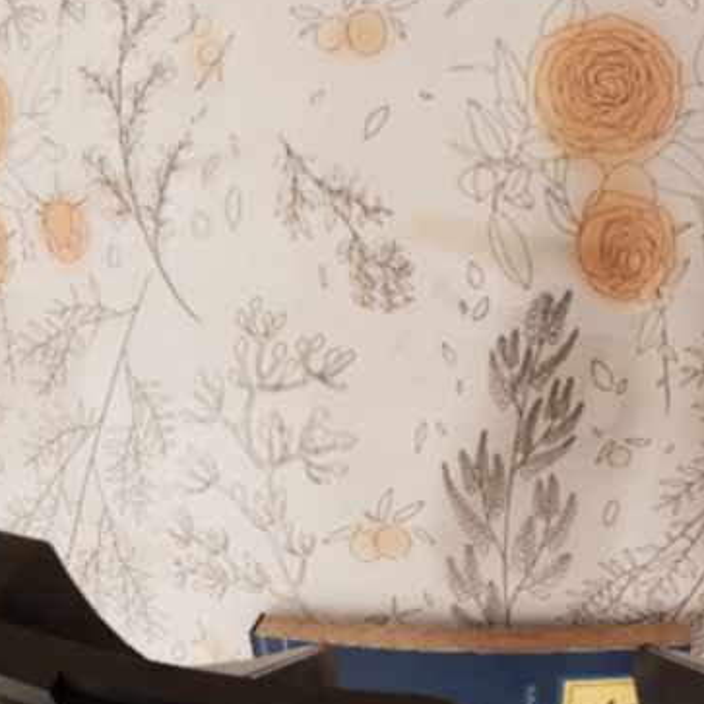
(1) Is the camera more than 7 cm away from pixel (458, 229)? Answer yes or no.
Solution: Yes
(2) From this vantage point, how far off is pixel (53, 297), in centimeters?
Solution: 19.6 cm
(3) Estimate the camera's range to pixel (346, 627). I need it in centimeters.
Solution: 19.0 cm
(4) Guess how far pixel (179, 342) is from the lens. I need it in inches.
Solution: 7.4 in
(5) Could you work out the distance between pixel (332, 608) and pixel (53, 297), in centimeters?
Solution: 12.8 cm
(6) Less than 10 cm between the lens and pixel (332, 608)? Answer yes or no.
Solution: No
